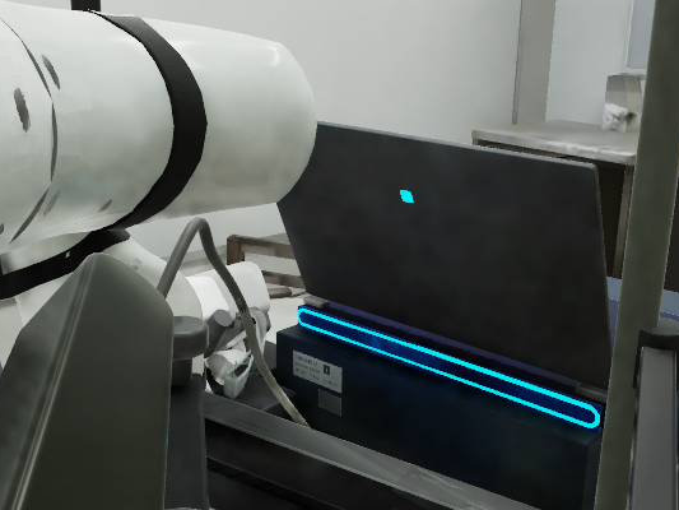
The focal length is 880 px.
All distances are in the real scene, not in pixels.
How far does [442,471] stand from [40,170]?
2.096ft

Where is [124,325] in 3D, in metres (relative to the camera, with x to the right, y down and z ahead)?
(-0.053, 0.017, 0.214)

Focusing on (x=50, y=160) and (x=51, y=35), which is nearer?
(x=50, y=160)

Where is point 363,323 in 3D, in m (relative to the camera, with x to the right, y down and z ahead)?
(0.027, 0.075, 0.963)

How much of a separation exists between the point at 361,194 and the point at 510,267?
6.52 inches

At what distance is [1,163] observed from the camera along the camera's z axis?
30.0 centimetres

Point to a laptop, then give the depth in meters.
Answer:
(395, 222), 0.842 meters

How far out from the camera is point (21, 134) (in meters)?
0.31

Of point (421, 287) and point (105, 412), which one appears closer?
point (105, 412)

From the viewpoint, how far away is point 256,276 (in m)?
1.05

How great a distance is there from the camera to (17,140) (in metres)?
0.31

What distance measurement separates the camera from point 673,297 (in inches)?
45.35

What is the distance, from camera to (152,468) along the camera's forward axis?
172mm

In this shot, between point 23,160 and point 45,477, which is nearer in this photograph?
point 45,477

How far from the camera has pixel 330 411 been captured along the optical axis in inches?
38.13

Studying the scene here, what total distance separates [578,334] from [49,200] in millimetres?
537

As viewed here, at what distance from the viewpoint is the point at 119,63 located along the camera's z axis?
1.344ft

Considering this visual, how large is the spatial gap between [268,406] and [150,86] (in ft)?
1.82
